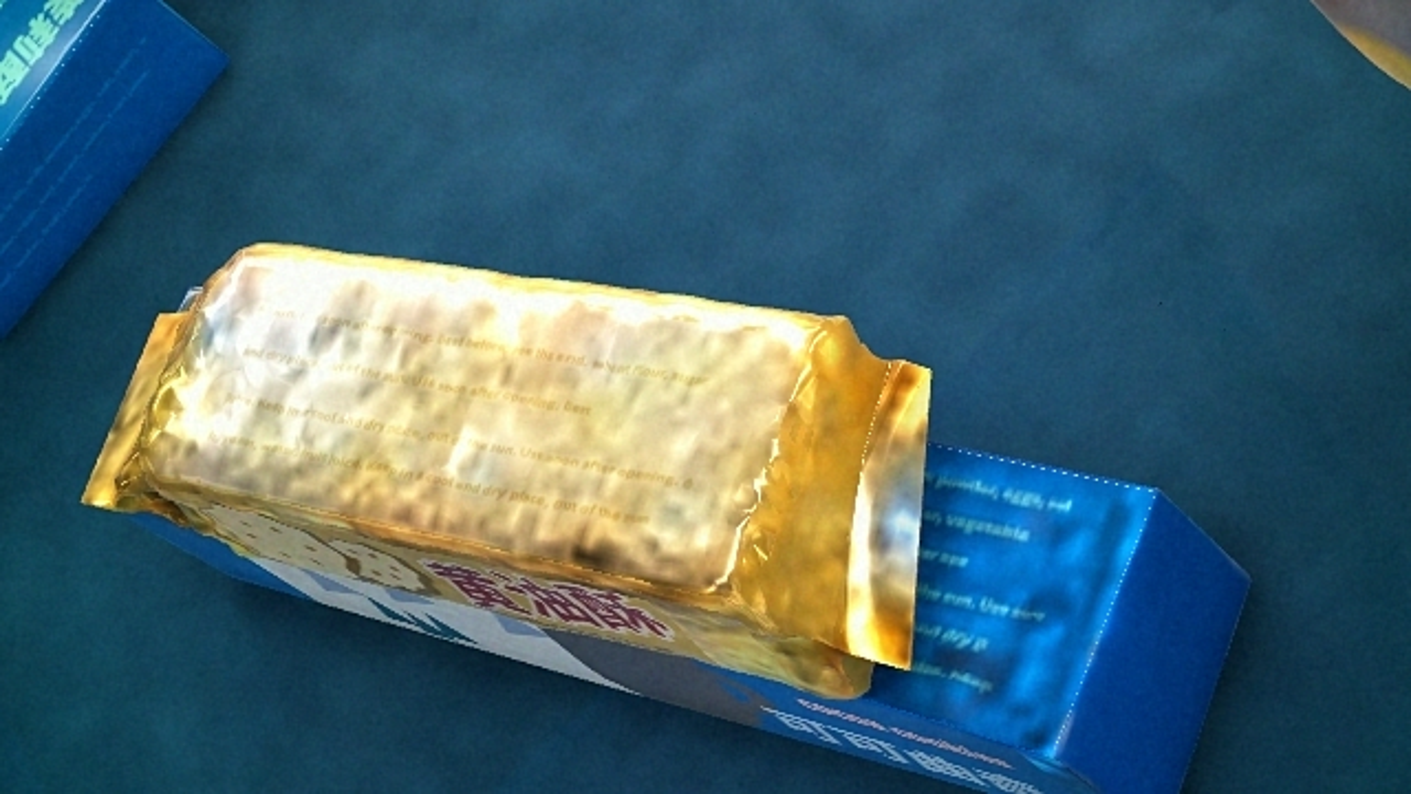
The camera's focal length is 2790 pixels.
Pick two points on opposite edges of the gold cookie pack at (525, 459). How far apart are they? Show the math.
Real span ≈ 6.6 cm
Endpoints: (489, 610), (569, 282)
Span in pixels = √((569 − 489)² + (610 − 282)²) = 338 px
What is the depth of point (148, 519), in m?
0.610
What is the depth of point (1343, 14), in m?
0.384
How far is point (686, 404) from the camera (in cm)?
49.0
